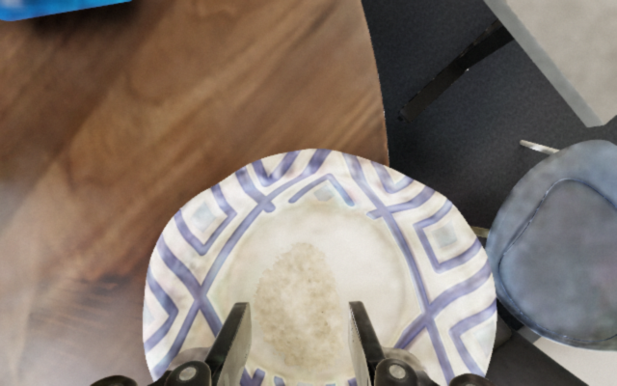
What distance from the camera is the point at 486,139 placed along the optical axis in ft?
3.982

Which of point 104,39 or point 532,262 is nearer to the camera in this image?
point 104,39

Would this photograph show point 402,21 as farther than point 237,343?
Yes

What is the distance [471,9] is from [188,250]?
157.3 centimetres

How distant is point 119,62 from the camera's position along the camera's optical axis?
0.133 m

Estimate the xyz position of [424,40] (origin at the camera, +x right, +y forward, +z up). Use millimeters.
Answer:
(530, 1173, 697)

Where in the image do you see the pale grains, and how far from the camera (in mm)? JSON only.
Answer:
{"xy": [303, 325], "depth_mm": 138}

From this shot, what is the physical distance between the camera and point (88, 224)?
14.0 cm

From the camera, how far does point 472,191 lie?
1233mm

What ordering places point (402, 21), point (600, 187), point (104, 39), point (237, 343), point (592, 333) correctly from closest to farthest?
point (237, 343)
point (104, 39)
point (600, 187)
point (592, 333)
point (402, 21)

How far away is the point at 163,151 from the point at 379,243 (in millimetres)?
127

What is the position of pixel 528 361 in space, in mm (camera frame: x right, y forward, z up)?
(696, 812, -532)

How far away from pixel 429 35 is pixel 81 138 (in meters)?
1.414

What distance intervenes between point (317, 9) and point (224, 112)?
7.2 cm

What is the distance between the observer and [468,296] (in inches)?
4.34

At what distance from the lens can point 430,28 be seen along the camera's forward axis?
3.835 ft

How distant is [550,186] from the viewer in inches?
30.59

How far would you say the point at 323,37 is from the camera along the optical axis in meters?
0.133
